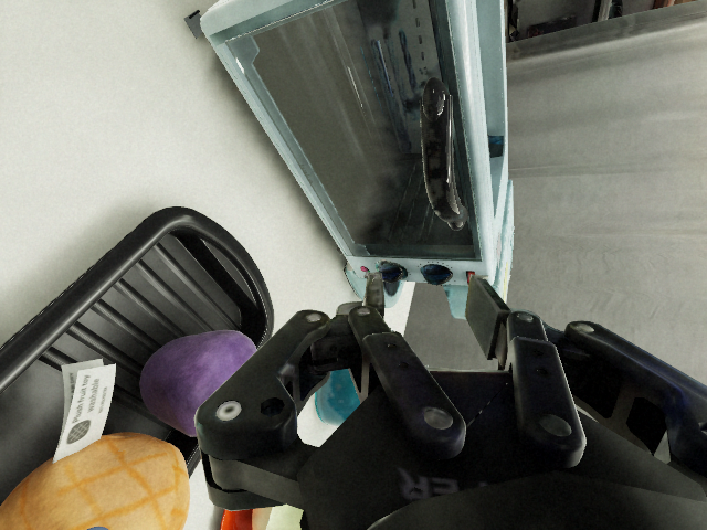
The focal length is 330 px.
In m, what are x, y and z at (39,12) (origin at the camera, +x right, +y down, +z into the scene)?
(-0.169, -0.136, 0.179)

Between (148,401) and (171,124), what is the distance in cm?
19.4

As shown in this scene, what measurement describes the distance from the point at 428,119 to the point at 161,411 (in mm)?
244

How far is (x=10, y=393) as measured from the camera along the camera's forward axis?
17.4 cm

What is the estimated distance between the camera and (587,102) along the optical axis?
4.514 ft

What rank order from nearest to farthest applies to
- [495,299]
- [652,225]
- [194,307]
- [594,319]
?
1. [495,299]
2. [194,307]
3. [594,319]
4. [652,225]

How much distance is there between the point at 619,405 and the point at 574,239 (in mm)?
1209

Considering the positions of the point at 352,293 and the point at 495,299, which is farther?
the point at 352,293

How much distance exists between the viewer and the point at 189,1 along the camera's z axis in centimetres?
25.5

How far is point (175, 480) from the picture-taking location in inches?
7.05

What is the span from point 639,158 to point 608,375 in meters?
1.434

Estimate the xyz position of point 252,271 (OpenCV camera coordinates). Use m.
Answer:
(-0.086, 0.005, 0.283)

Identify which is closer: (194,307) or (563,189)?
(194,307)

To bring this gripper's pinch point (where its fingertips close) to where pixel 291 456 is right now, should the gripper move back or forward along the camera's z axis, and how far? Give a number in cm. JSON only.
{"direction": "back", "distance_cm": 9.4}

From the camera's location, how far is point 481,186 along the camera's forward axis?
264 mm

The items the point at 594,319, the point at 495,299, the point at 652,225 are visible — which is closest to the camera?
the point at 495,299

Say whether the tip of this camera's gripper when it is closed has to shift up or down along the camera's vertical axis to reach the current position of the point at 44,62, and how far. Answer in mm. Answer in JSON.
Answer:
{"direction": "up", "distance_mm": 125}

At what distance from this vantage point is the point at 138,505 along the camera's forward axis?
16.0 cm

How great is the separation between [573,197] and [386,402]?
1354 mm

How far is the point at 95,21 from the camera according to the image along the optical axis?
20.2 centimetres

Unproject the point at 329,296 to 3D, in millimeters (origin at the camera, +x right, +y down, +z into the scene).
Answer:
(-32, 43, 452)

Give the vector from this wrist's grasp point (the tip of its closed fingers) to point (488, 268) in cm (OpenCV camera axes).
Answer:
(10.5, -1.0, 17.4)

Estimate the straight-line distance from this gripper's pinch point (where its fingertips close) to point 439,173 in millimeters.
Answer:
94

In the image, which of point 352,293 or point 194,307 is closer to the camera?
point 194,307

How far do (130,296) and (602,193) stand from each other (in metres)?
1.379

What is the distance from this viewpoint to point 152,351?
0.784 ft

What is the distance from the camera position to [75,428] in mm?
163
